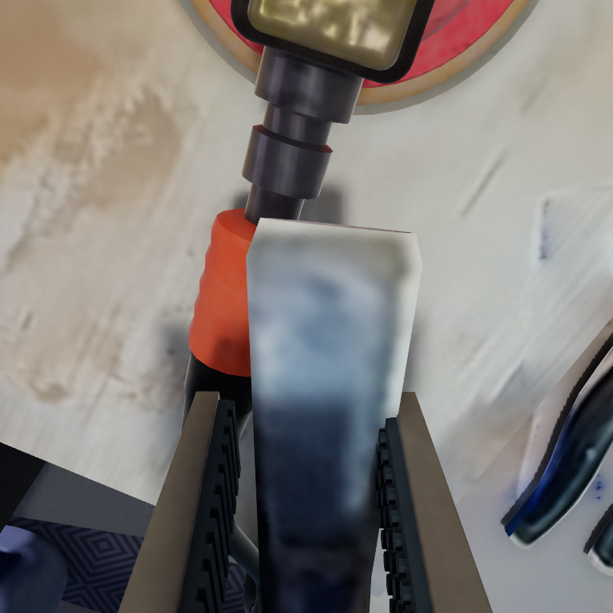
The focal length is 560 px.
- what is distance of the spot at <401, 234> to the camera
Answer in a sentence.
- The range from the camera to the spot at <401, 234> is 8.3 centimetres.
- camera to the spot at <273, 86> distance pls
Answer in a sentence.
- The estimated depth of the spot at <273, 86> from the camera is 11.3 centimetres.
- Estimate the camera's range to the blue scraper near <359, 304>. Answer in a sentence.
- The blue scraper near <359, 304> is at a depth of 8.9 centimetres.
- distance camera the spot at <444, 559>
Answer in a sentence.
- The range from the camera to the spot at <444, 559> is 7.7 centimetres.
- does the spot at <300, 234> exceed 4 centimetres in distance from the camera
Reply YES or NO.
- YES
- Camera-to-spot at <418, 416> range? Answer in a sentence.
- Along the camera's viewing axis, the spot at <418, 416> is 10.0 centimetres out.
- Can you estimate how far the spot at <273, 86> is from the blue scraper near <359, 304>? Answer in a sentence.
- The straight-line distance between the blue scraper near <359, 304> and the spot at <273, 86> is 5.2 centimetres.
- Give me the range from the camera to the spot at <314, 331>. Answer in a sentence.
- In camera coordinates, the spot at <314, 331> has a depth of 9.2 centimetres.
